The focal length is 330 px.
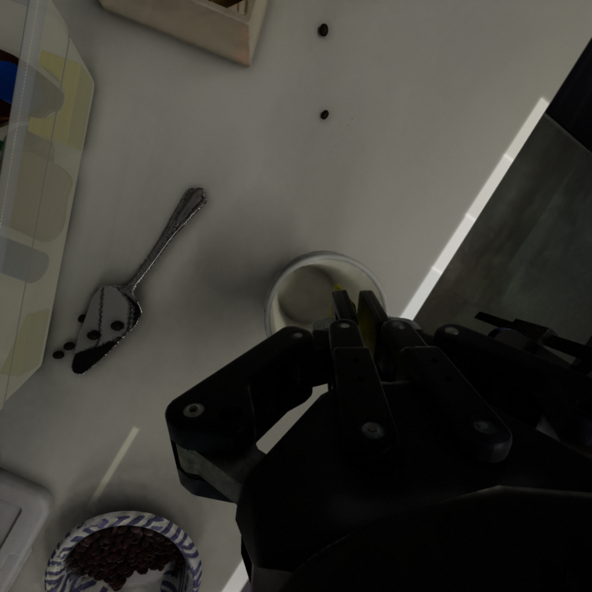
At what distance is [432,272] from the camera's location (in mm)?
363

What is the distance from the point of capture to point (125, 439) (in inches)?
13.94

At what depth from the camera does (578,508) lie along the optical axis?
3.9 centimetres

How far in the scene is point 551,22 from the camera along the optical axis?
0.34 m

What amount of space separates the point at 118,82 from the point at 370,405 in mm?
362

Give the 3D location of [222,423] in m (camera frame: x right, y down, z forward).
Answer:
(-0.018, 0.032, 0.082)

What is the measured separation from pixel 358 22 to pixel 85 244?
0.34 m

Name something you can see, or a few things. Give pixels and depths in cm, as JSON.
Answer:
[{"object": "metal cake server", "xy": [115, 310], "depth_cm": 32.0}]

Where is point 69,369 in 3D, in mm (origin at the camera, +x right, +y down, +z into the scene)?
(-231, 74, 337)

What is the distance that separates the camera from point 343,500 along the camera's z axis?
2.59 inches

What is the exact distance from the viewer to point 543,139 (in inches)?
48.69

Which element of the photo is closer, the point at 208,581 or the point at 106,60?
the point at 106,60

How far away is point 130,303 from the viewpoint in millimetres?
319

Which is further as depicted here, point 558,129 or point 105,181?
point 558,129

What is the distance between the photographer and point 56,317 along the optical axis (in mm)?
328

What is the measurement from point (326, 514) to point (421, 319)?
1323mm

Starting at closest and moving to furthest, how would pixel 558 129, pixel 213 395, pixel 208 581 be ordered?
pixel 213 395
pixel 208 581
pixel 558 129

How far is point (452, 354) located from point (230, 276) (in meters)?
0.26
